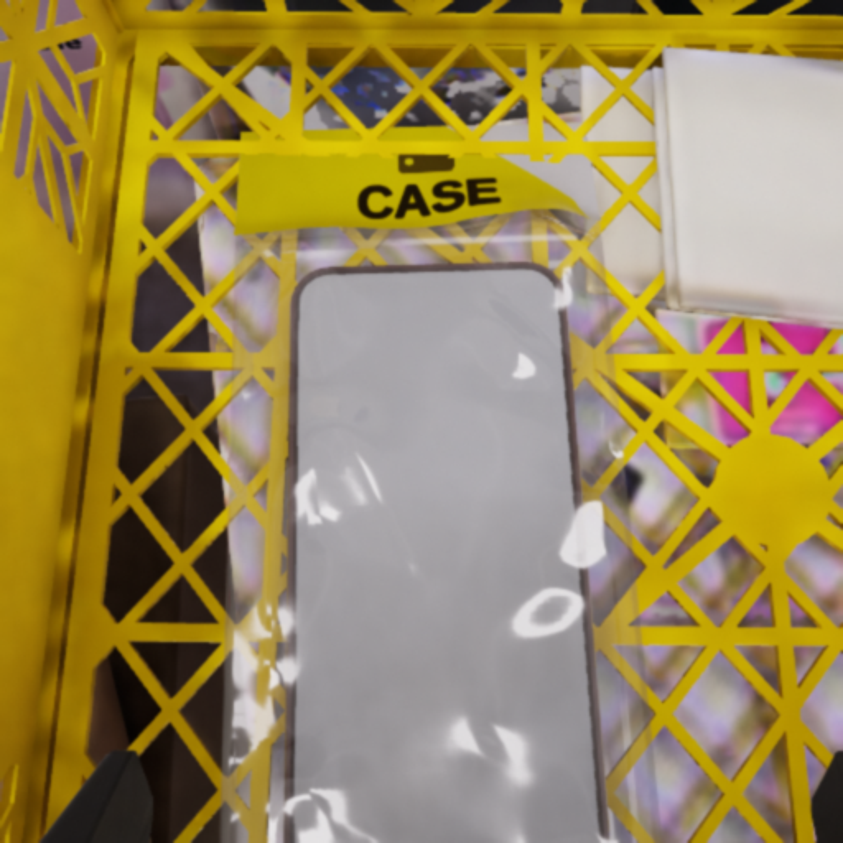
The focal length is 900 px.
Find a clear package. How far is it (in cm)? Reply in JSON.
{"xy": [493, 484], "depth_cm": 22.5}
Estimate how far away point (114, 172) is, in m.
0.26
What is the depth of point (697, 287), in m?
0.24
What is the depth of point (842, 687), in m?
0.23
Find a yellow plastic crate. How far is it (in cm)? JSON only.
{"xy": [55, 445], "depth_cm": 23.0}
